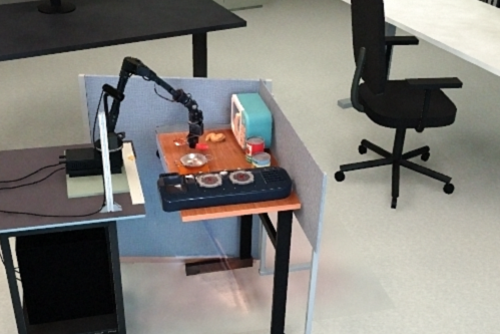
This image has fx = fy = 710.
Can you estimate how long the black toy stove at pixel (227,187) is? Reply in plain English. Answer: The overall length of the black toy stove at pixel (227,187) works out to 0.45 meters.
